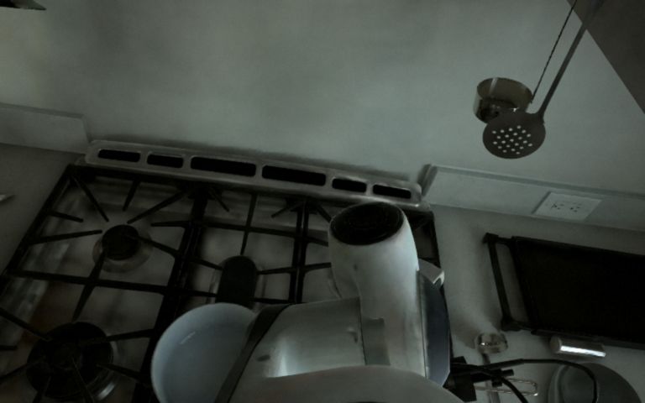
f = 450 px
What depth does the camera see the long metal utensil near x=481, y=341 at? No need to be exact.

around 31 inches

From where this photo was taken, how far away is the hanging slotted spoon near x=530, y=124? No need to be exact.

around 23 inches

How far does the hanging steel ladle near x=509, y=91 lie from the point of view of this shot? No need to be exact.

around 26 inches

